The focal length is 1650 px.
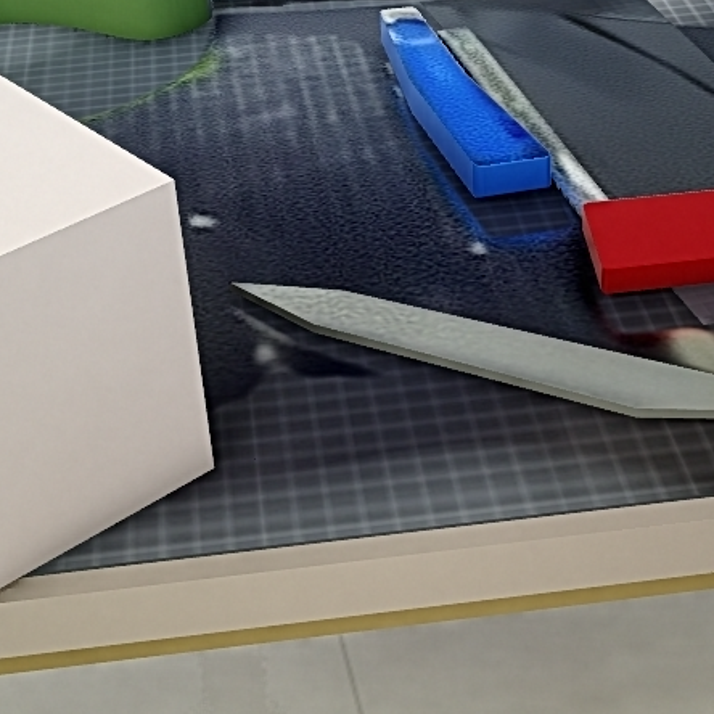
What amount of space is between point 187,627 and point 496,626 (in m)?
1.092

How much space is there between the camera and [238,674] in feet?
4.947

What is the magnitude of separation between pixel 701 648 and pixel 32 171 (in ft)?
3.796

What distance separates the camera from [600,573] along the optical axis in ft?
1.587

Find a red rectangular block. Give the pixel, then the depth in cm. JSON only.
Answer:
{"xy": [713, 217], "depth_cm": 59.9}

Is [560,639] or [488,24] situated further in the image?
[560,639]

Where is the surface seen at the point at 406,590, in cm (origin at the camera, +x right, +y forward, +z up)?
(1.4, 47.9, -6.8)

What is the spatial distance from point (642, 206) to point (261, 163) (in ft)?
0.537

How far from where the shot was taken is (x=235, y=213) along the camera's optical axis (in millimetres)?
647

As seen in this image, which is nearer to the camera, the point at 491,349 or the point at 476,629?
the point at 491,349

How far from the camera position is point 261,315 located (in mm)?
583

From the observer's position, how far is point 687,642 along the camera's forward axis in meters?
1.507

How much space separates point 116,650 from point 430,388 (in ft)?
0.453

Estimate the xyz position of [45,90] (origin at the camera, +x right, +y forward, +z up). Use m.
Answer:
(-0.141, 0.755, 0.121)

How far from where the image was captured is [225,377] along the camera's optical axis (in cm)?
55.2

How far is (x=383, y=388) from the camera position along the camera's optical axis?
541 millimetres

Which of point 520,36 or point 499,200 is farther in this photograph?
point 520,36

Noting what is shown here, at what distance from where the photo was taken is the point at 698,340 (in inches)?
21.78
